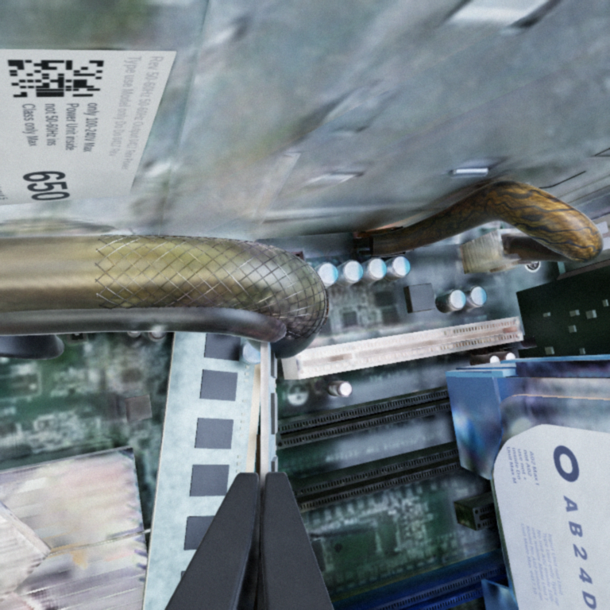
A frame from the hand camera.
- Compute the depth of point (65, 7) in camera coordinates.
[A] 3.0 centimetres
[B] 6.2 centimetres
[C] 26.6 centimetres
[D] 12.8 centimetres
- B
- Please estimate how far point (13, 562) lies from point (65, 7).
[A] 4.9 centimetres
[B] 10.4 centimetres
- B
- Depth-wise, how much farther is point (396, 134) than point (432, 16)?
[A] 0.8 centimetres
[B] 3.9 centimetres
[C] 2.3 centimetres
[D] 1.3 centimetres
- B
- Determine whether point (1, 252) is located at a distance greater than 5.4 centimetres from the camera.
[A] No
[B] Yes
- B
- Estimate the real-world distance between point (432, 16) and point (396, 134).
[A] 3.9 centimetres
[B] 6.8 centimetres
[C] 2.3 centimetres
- A
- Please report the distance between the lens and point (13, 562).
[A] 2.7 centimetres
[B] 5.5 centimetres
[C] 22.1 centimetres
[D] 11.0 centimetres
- D
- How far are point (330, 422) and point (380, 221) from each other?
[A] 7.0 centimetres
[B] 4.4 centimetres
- A
